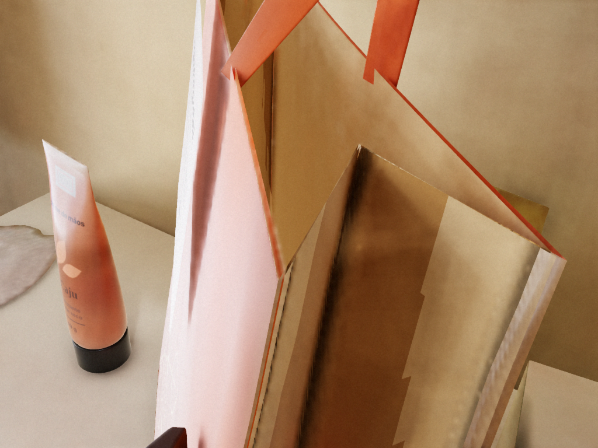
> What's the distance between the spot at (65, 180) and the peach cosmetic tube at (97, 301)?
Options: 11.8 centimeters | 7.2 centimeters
7.2 centimeters
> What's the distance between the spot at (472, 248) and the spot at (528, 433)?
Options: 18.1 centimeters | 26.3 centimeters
18.1 centimeters
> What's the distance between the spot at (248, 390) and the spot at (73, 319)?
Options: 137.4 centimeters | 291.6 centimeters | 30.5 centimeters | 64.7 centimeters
30.5 centimeters
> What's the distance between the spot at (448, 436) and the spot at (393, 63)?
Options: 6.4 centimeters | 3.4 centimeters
6.4 centimeters
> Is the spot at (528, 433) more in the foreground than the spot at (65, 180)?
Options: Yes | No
Yes
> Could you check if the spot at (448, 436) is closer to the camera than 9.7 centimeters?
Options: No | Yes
Yes
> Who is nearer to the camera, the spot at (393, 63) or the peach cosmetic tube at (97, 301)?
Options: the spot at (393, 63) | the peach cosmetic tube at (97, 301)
the spot at (393, 63)
